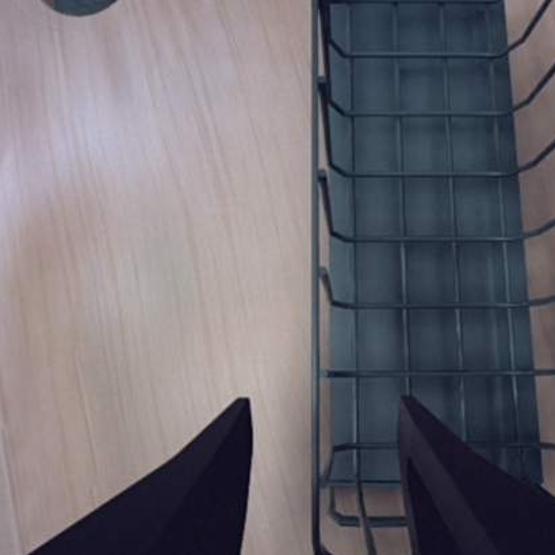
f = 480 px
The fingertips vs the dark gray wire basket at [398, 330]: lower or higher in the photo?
lower
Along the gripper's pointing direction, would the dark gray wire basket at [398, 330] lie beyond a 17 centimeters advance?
nope
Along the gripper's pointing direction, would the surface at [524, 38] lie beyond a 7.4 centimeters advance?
yep
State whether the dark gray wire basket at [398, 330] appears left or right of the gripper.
right
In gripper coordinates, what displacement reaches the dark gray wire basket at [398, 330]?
right 3.2 centimeters; down 2.7 centimeters; forward 8.3 centimeters
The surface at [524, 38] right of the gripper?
yep
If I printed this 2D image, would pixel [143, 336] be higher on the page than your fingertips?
yep
